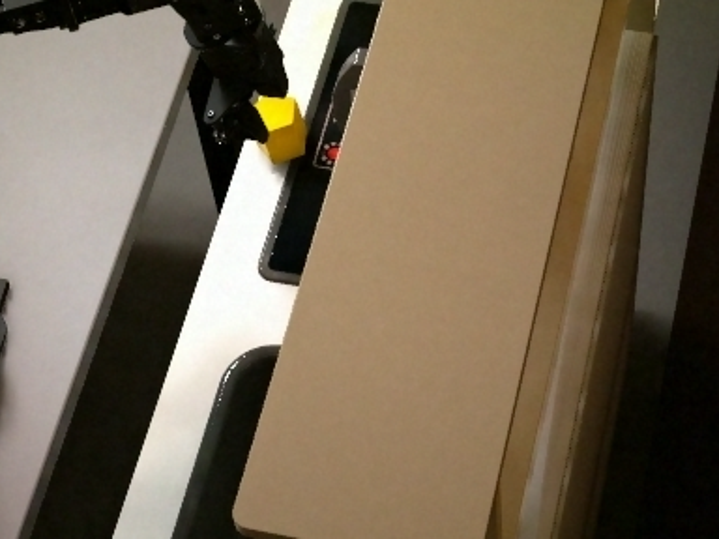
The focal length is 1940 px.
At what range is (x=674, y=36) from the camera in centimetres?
223.0

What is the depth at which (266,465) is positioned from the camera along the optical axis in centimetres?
91.4

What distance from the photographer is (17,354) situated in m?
1.559

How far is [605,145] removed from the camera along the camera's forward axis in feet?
4.865

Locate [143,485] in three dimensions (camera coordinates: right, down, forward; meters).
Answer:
(-0.152, 0.152, 1.358)

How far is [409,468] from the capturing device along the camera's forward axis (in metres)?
0.907

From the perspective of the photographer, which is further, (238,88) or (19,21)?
(238,88)

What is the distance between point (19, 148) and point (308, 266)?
755 millimetres

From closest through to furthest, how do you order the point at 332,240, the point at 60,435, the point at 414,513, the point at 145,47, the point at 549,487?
the point at 414,513 → the point at 332,240 → the point at 549,487 → the point at 60,435 → the point at 145,47

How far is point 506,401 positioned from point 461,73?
0.647 ft

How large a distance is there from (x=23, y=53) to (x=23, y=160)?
0.117 m

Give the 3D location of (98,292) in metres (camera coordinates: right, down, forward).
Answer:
(-0.214, 0.019, 1.585)

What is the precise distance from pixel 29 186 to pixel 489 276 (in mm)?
773

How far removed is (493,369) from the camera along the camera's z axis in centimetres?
93.2

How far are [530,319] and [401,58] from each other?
175 mm

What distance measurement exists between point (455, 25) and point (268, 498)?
0.293m

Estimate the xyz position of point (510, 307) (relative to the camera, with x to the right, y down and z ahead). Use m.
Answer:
(0.074, 0.019, 0.949)

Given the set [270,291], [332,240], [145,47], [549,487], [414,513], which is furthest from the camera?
[145,47]

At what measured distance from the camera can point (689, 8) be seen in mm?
2250

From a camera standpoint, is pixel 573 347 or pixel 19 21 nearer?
pixel 19 21

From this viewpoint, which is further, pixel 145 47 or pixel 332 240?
pixel 145 47

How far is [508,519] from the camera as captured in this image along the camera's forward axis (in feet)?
3.405

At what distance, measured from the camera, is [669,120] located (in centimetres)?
216.8
